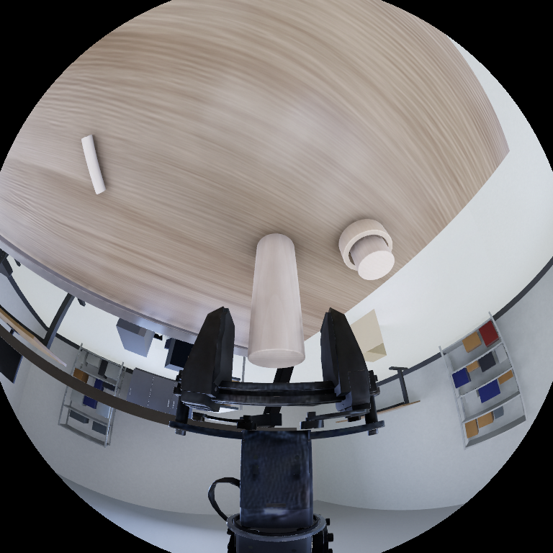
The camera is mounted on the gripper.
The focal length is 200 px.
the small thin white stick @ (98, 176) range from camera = 0.097 m
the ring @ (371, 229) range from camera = 0.129 m
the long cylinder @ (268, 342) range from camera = 0.090 m
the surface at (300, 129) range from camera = 0.096 m
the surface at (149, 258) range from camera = 0.166 m
